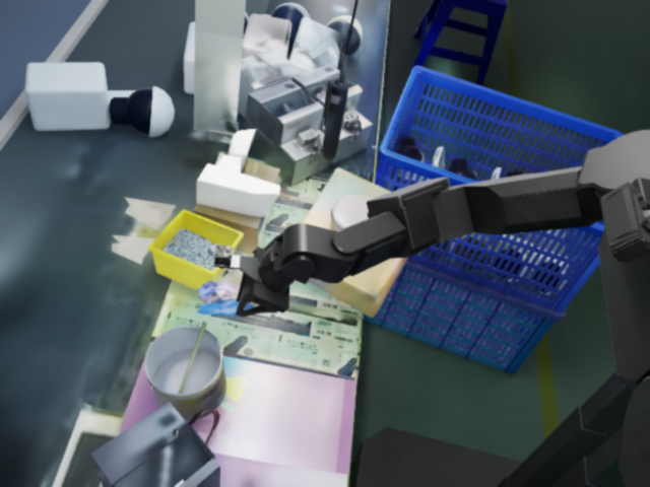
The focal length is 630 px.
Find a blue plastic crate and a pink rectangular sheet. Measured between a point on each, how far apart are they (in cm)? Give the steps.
Blue plastic crate: pixel (579, 125), depth ~ 197.9 cm
Pink rectangular sheet: pixel (296, 422), depth ~ 110.6 cm
Offset across the image ~ 109.5 cm
Depth offset = 197.9 - 110.6 = 87.3 cm
Total distance = sqrt(offset across the image**2 + depth offset**2) = sqrt(109.5**2 + 87.3**2) = 140.0 cm
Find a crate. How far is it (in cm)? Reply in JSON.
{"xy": [472, 318], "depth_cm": 206.9}
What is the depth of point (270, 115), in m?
1.440
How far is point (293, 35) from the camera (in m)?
1.815
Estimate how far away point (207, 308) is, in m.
1.051
